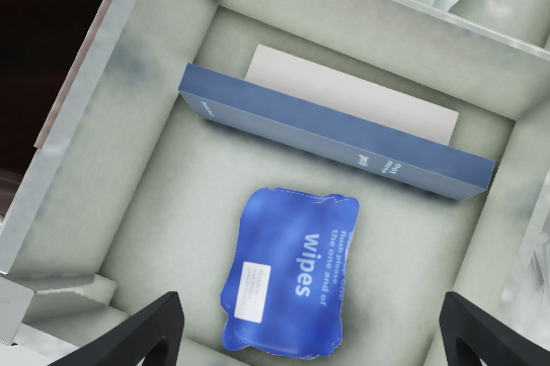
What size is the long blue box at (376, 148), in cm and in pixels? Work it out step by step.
Actual size ≈ 18.3 cm
Opposite edges: (179, 85), (488, 184)
Size in the image = √((488 − 179)² + (184 − 85)²) = 324 px
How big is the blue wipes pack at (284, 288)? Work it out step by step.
Actual size ≈ 9.9 cm
Opposite edges: (276, 354), (297, 191)
Size in the image = √((297 − 276)² + (354 − 191)²) = 164 px
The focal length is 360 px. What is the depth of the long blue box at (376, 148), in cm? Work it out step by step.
Distance from the camera = focal length × actual size / size in the image = 360 × 18.3 / 324 = 20.3 cm
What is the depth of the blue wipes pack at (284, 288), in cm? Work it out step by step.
Distance from the camera = focal length × actual size / size in the image = 360 × 9.9 / 164 = 21.7 cm
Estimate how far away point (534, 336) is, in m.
0.197
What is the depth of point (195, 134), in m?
0.242
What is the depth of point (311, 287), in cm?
21.4
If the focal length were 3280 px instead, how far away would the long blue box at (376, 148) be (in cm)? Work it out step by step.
Distance from the camera = focal length × actual size / size in the image = 3280 × 18.3 / 324 = 185.3 cm
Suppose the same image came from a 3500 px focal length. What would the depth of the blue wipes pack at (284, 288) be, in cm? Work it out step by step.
Distance from the camera = focal length × actual size / size in the image = 3500 × 9.9 / 164 = 211.3 cm
